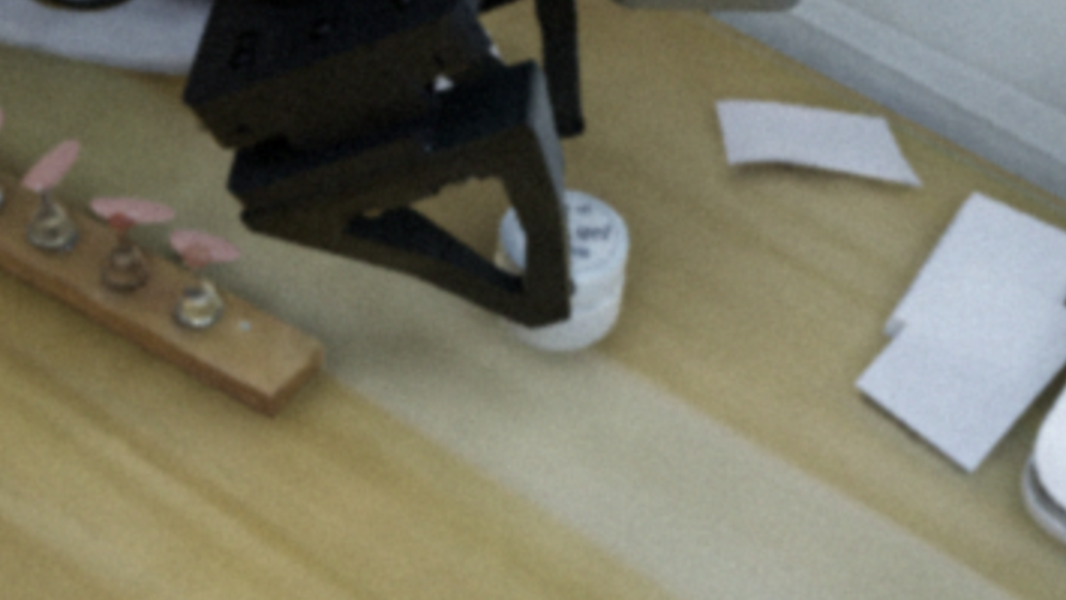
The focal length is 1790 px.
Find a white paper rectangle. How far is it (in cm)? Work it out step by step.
Position in the image: (746, 133)
Edge pixels: (724, 130), (900, 150)
Apparent span = sqrt((900 - 724)^2 + (150 - 130)^2) = 177 px
Real span: about 5.5 cm
Depth = focal length * real span / apparent span = 1790 * 5.5 / 177 = 55.6 cm
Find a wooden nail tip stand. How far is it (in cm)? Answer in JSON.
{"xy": [259, 364], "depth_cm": 44.0}
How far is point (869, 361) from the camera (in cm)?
48.4
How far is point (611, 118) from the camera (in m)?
0.540
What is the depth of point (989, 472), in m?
0.462
